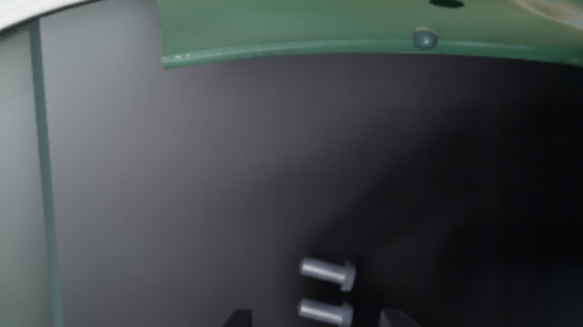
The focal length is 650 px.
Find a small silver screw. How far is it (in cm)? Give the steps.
Position in the image: (346, 274)
Endpoints: (301, 271), (355, 275)
Span in pixels = sqrt((355 - 301)^2 + (275 - 271)^2) = 54 px
Physical span ≈ 1.0 cm
Depth = focal length * physical span / span in pixels = 650 * 1.0 / 54 = 12.0 cm
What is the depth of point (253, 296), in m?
0.13
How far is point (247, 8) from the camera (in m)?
0.09
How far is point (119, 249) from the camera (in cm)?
12.4
